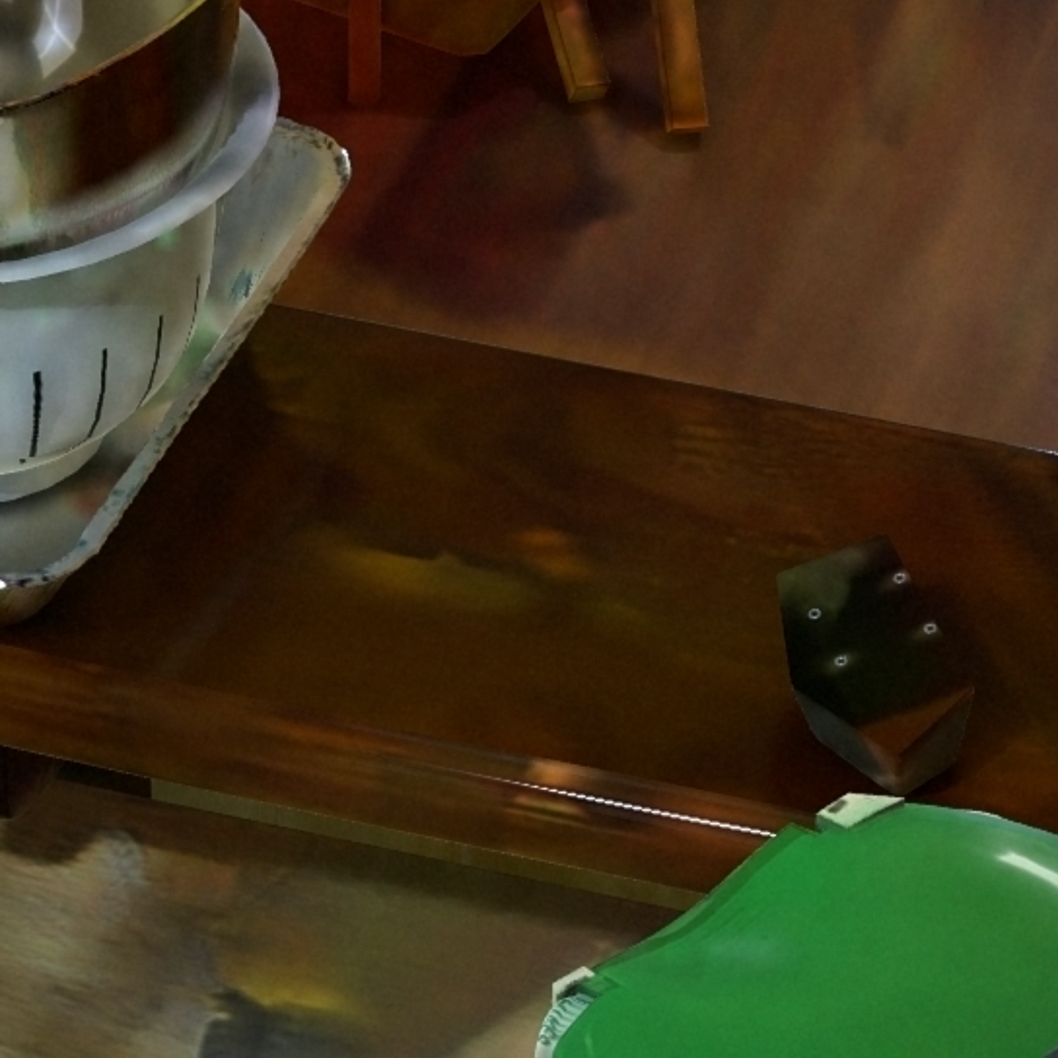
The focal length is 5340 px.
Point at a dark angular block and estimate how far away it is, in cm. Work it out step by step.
Location: (899, 693)
Opposite edges: (809, 562), (932, 777)
Size in pixels = √((932 − 809)² + (777 − 562)²) = 248 px
True size ≈ 9.9 cm
Depth = focal length × true size ÷ size in pixels = 5340 × 9.9 ÷ 248 = 213.2 cm
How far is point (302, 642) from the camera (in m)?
2.078
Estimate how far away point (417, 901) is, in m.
2.194
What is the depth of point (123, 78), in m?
1.978
